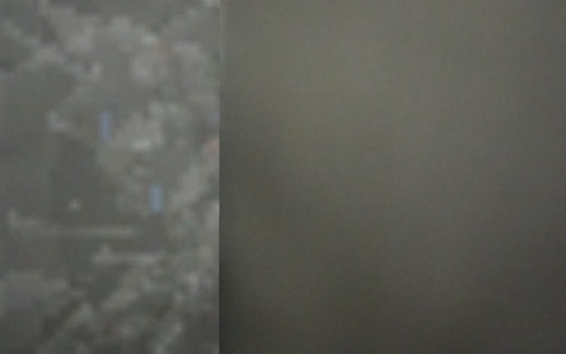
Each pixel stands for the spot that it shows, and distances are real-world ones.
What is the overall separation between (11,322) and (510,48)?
103.1 centimetres

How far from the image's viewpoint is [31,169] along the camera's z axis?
3.234ft

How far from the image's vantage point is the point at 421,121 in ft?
3.653

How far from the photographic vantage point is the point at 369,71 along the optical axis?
1.151 m

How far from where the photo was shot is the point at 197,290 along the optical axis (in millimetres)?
1457

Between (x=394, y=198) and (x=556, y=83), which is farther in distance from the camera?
(x=394, y=198)

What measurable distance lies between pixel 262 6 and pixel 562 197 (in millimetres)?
743

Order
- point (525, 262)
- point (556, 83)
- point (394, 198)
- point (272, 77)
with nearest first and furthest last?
point (556, 83) < point (525, 262) < point (394, 198) < point (272, 77)

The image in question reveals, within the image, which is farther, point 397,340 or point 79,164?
point 397,340

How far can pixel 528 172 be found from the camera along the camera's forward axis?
1.023 meters

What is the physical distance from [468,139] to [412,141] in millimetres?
111

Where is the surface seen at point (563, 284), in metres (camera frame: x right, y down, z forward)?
(0.524, 0.201, 1.034)

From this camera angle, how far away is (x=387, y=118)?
1153mm

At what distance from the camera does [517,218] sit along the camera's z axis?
105.2cm

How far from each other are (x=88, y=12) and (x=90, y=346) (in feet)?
2.248

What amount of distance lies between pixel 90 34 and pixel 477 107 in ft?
2.433

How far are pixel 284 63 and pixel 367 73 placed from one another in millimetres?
207

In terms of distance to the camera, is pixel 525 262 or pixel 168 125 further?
pixel 168 125

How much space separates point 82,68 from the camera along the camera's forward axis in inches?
40.76

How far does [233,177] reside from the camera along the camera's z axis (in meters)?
1.419

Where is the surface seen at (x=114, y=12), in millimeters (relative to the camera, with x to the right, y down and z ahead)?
(-327, -318, 1073)

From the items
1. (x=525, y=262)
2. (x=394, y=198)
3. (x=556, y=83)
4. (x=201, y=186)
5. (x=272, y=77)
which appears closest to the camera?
(x=556, y=83)

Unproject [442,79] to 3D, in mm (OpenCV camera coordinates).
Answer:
(310, -190, 1072)
